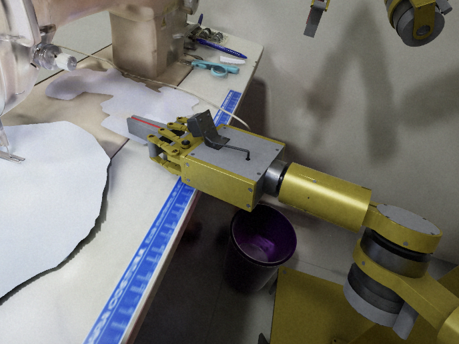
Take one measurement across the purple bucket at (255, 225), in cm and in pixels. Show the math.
True size ≈ 32.3 cm
Opposite edges: (224, 275), (283, 214)
Size in the image = √((283 − 224)² + (275 − 214)²) = 85 px
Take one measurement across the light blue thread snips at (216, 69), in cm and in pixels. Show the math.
True size ≈ 10.9 cm
Opposite edges: (189, 65), (238, 73)
Size in the image = √((238 − 189)² + (73 − 65)²) = 50 px
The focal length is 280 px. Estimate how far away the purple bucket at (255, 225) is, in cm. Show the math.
Depth = focal length × true size / size in the image = 280 × 32.3 / 85 = 106.4 cm
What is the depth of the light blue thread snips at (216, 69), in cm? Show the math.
Depth = focal length × true size / size in the image = 280 × 10.9 / 50 = 61.0 cm
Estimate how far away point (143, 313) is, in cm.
25.7
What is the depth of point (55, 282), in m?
0.250
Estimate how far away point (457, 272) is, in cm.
46.2
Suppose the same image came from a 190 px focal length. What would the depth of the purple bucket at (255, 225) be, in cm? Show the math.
Depth = focal length × true size / size in the image = 190 × 32.3 / 85 = 72.2 cm
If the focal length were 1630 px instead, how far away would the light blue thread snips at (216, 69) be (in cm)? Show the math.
Depth = focal length × true size / size in the image = 1630 × 10.9 / 50 = 355.3 cm
